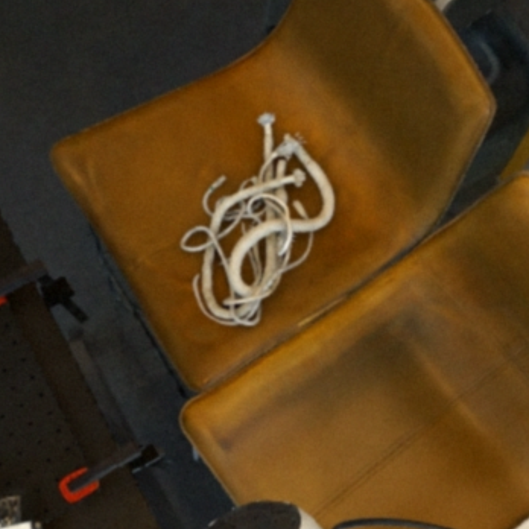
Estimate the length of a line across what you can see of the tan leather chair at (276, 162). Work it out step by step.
True size ≈ 42.7 cm
Opposite edges: (206, 75), (372, 279)
Size in pixels = √((372 − 206)² + (279 − 75)²) = 263 px
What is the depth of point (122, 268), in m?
1.025
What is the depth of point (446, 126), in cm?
86.7
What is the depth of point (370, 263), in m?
1.009
